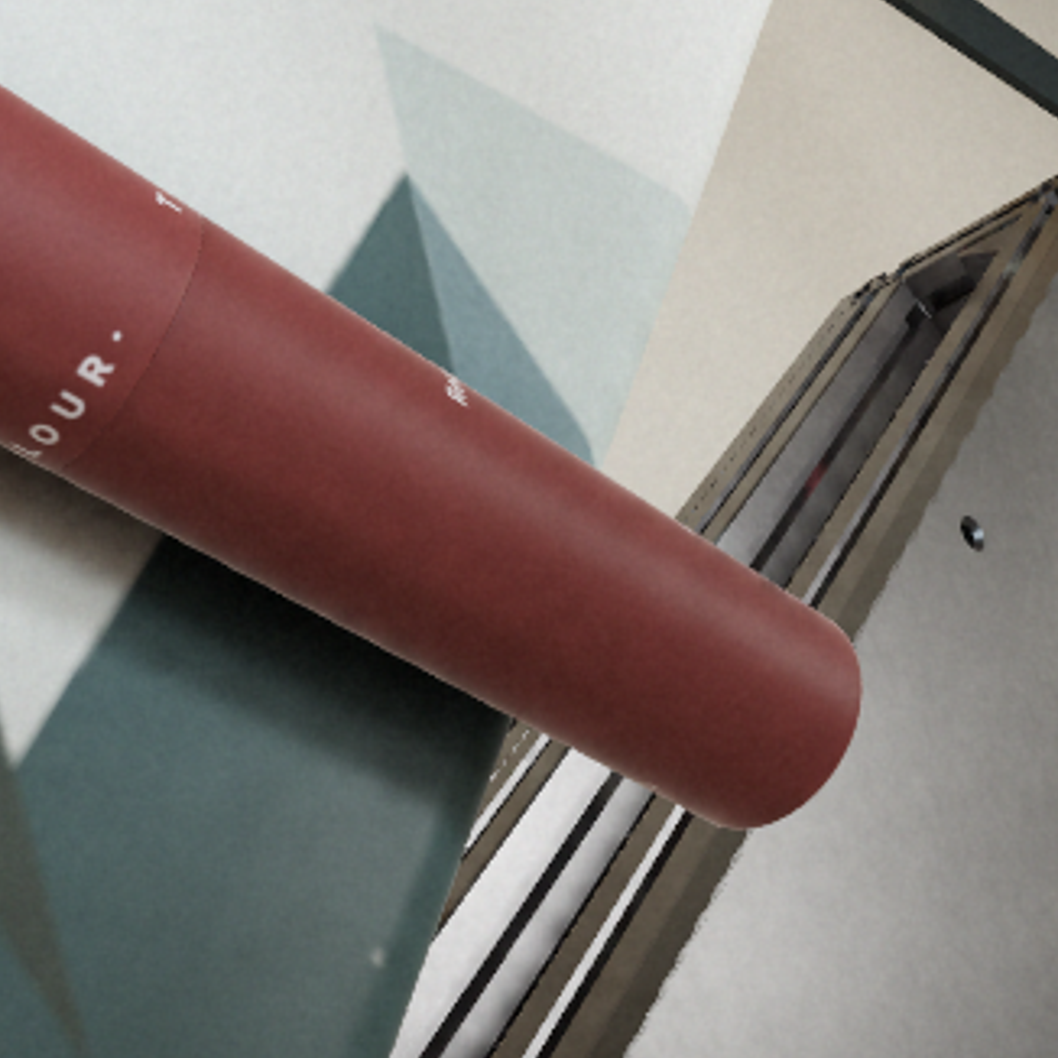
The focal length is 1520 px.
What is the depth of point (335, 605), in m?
0.121
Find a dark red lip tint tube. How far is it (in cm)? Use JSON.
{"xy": [592, 579], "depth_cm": 12.3}
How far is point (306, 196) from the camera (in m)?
0.152
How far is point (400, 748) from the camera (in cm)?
13.4
